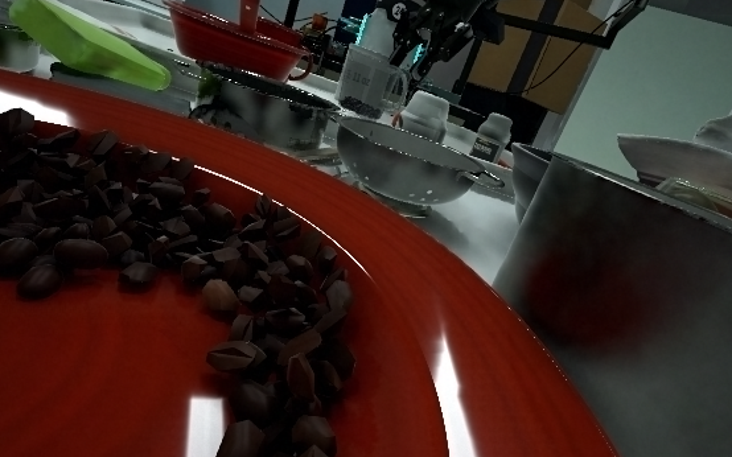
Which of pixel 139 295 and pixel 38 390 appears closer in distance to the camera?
pixel 38 390

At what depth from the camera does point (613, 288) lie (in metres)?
0.092

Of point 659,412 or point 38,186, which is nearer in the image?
point 659,412

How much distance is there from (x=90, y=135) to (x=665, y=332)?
187mm

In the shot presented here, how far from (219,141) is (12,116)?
6.5cm

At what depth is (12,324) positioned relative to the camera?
8.4cm

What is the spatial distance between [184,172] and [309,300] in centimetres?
7.3

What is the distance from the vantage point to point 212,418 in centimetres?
8.0

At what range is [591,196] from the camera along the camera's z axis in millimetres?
98

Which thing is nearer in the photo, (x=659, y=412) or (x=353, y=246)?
(x=659, y=412)

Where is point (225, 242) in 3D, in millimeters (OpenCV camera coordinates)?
(-46, 4, 134)

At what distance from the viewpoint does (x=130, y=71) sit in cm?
26.2

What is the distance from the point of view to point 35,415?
7.0 centimetres

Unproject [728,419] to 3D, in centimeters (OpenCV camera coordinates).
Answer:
(7.8, 4.1, 8.4)

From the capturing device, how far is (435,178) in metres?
0.213

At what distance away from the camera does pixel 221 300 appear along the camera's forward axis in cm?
10.6
